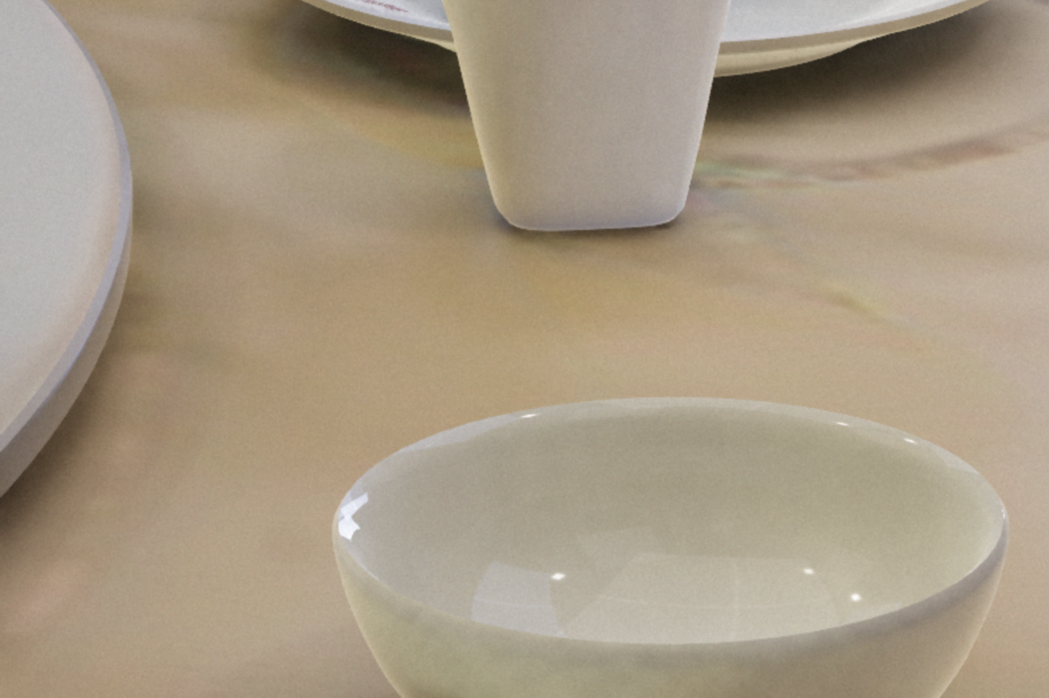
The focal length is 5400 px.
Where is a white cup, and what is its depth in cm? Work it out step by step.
Location: (608, 100)
Edges: (460, 66), (716, 57)
Size in the image = sqrt((716 - 460)^2 + (66 - 57)^2) = 256 px
Physical size ≈ 5.8 cm
Distance = focal length * physical size / size in the image = 5400 * 5.8 / 256 = 122.3 cm
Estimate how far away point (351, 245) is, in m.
1.217
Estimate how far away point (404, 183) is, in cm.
125.9
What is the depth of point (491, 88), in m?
1.211
